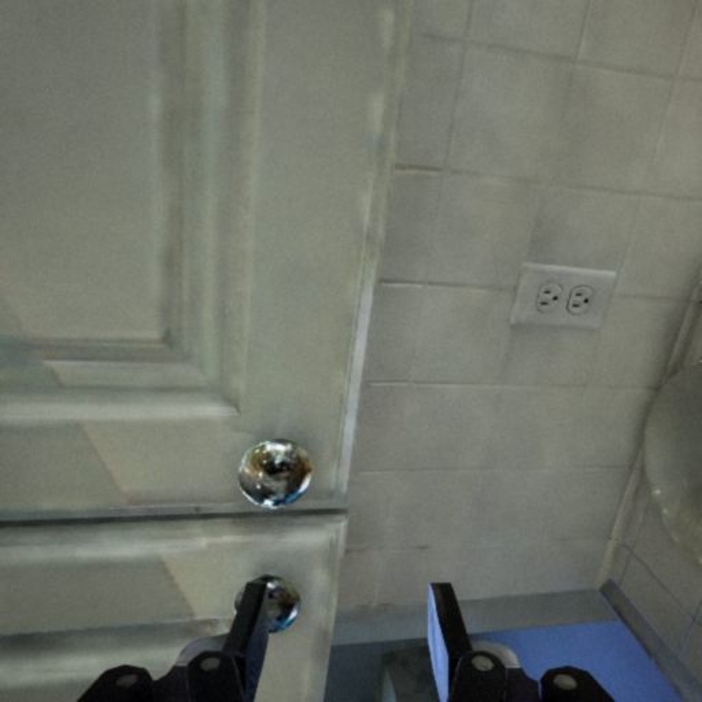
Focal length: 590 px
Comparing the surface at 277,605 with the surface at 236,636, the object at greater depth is the surface at 277,605.
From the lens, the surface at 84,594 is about 11.2 inches away.
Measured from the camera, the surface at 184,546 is 11.3 inches away.
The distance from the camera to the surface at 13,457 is 9.9 inches.
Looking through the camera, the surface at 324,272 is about 9.8 inches away.
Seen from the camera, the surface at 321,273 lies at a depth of 9.8 inches.
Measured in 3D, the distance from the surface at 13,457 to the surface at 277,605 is 5.4 inches.
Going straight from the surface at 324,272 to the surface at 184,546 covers 6.0 inches.
